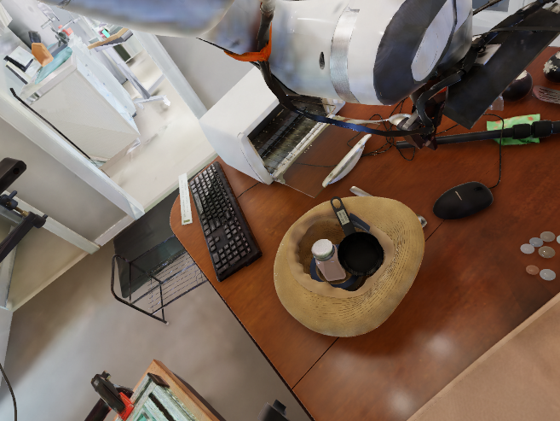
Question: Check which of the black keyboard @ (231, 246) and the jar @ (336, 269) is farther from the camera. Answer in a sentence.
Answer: The black keyboard, it's more distant.

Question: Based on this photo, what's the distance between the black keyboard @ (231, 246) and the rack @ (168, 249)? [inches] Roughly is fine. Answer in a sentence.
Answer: It comes to 40in.

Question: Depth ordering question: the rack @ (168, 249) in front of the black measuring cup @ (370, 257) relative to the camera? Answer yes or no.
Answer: No

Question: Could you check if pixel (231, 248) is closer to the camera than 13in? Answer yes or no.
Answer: No

